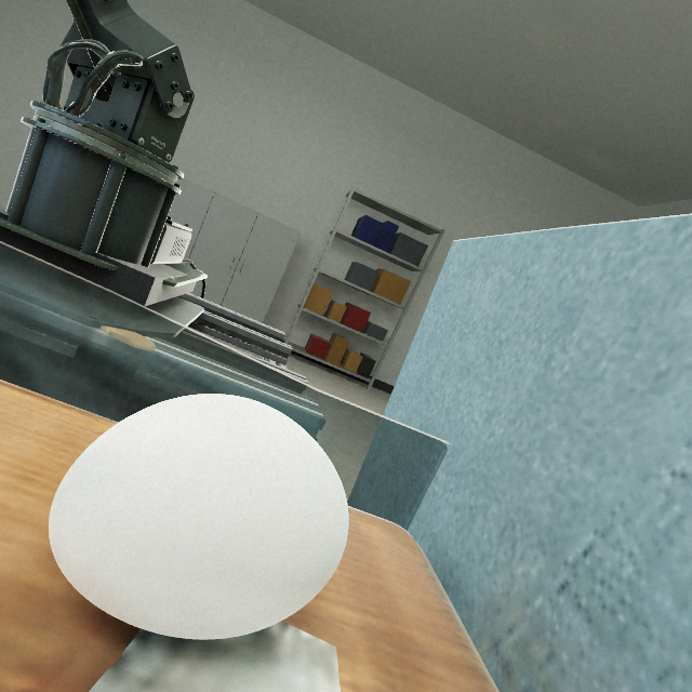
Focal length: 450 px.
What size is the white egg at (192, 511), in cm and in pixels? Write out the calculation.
True size ≈ 4.2 cm
Endpoints: (110, 429), (294, 613)
Apparent size = √((294 - 110)² + (613 - 429)²) = 260 px
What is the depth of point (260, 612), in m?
0.069
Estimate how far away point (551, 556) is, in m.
0.124
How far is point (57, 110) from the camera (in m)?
0.256
